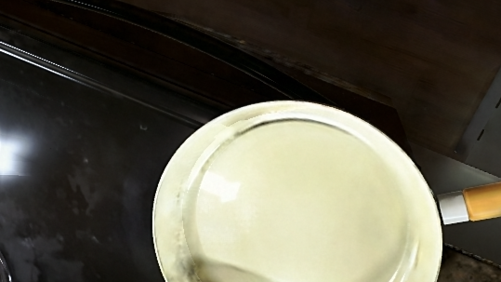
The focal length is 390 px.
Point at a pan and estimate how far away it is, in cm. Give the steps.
Location: (297, 266)
Opposite edges: (152, 234), (442, 234)
Size in the image = 442 − 152 = 290 px
True size ≈ 29.7 cm
Depth = focal length × true size / size in the image = 390 × 29.7 / 290 = 39.9 cm
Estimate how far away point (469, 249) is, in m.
0.580
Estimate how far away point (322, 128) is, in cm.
39.7
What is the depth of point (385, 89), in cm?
125.8
